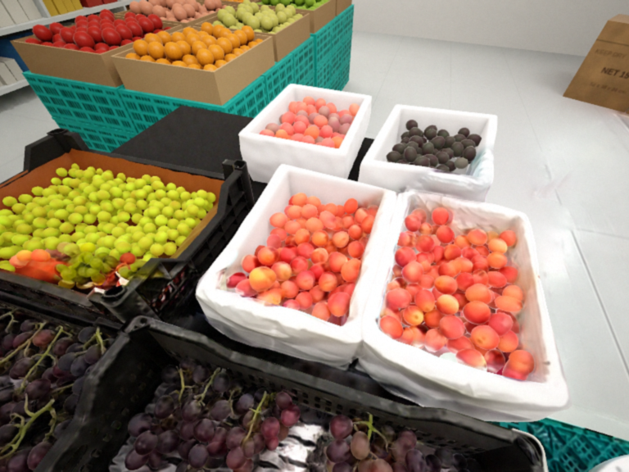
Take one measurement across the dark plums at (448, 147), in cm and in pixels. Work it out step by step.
Actual span ≈ 21.0 cm
Edge pixels: (401, 140), (476, 152)
Apparent span = √((476 - 401)² + (152 - 140)²) = 76 px
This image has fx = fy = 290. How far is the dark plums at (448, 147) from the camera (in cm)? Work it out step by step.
Depth = focal length · actual span / apparent span = 290 · 21.0 / 76 = 80.1 cm
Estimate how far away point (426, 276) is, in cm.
54.4
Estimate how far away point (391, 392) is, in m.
0.479
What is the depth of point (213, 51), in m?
1.223
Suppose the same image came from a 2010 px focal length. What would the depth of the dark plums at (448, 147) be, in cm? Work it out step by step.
Depth = focal length · actual span / apparent span = 2010 · 21.0 / 76 = 555.4 cm
